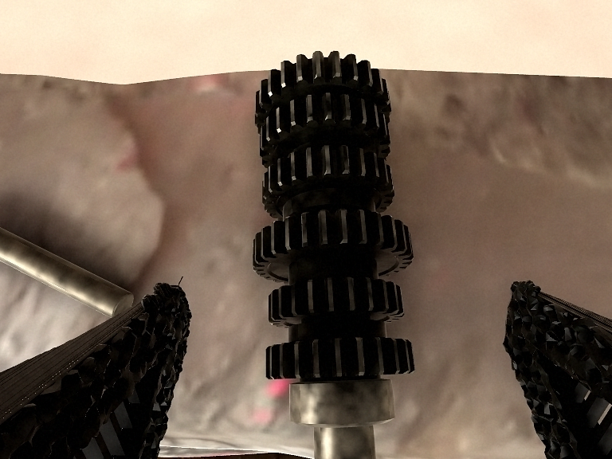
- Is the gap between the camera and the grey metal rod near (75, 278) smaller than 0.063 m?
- No.
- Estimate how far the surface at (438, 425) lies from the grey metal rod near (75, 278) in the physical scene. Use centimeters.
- 14 cm.
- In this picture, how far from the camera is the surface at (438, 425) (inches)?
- 5 in.
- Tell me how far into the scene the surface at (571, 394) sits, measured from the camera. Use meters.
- 0.08 m.
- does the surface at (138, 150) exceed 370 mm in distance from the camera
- No.
